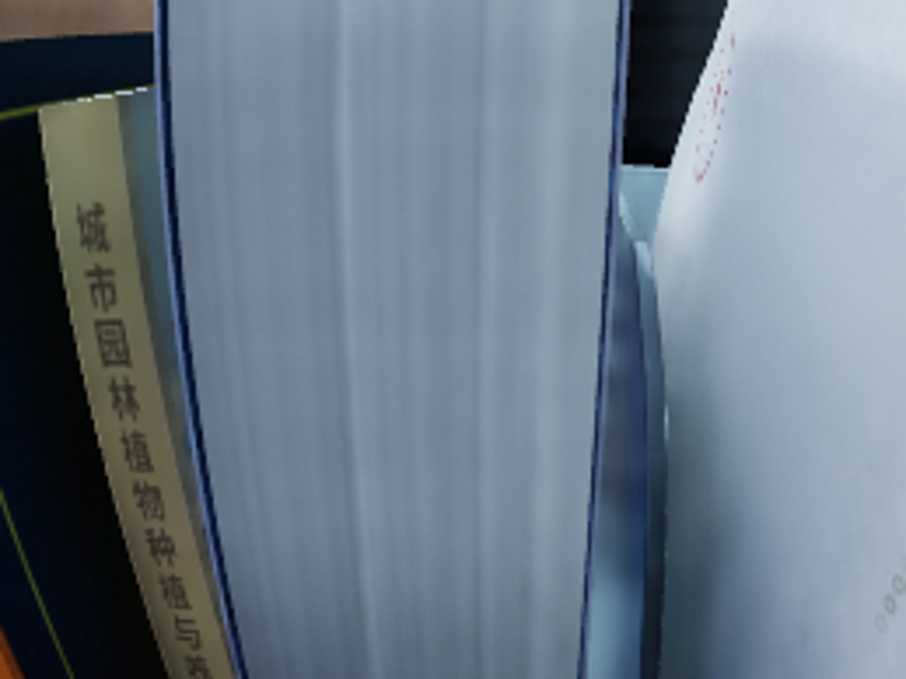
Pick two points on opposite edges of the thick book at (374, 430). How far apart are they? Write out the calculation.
Real span ≈ 1.7 cm
Edges: (189, 422), (604, 442)
Span in pixels = √((604 − 189)² + (442 − 422)²) = 415 px
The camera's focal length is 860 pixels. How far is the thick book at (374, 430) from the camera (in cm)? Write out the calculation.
Distance = focal length × real span / span in pixels = 860 × 1.7 / 415 = 3.5 cm
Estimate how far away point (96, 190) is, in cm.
8.7
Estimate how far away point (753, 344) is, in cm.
12.7
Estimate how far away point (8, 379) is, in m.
0.095
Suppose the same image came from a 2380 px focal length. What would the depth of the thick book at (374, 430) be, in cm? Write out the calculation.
Distance = focal length × real span / span in pixels = 2380 × 1.7 / 415 = 9.7 cm
